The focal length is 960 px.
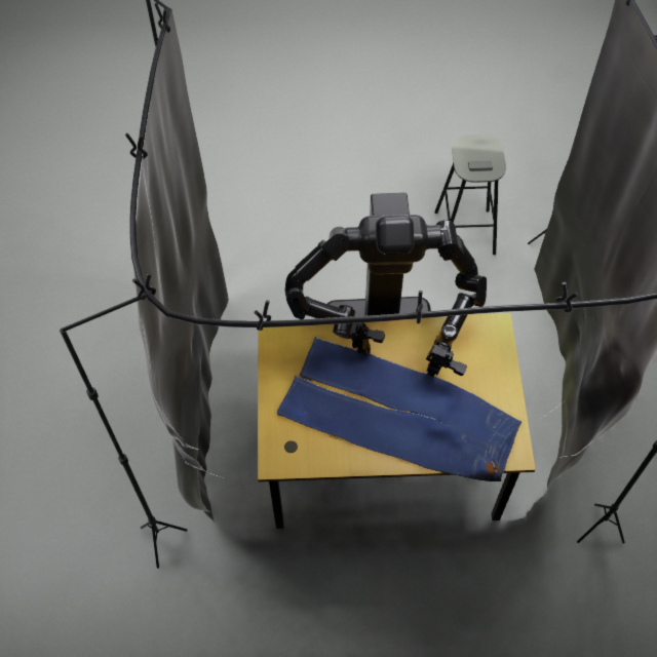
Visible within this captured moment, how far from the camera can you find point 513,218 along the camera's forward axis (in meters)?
5.791

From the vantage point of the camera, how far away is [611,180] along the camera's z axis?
4236 mm

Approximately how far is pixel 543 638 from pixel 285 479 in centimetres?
148.5

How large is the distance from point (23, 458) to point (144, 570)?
35.79 inches

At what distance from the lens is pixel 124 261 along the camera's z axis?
5643mm

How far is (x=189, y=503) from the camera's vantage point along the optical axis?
4.285 m

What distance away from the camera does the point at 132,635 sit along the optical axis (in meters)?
4.527

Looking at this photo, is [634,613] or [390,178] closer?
[634,613]

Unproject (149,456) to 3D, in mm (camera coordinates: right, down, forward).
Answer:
(-933, 666, 5001)

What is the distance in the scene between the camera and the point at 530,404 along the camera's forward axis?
5142mm

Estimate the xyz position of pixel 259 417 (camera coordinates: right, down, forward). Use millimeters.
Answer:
(-309, 396, 4283)

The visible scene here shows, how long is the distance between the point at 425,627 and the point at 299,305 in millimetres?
1690

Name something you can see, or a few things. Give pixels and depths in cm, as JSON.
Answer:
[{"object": "blue jeans", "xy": [446, 414], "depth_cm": 426.8}, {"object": "white stool", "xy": [475, 163], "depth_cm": 514.2}]

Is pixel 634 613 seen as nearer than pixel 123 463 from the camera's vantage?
No

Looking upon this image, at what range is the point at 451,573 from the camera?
4673 mm

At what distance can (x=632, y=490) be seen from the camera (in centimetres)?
488.9

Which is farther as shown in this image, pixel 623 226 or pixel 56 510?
pixel 56 510

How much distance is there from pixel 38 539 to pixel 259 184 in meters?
2.480
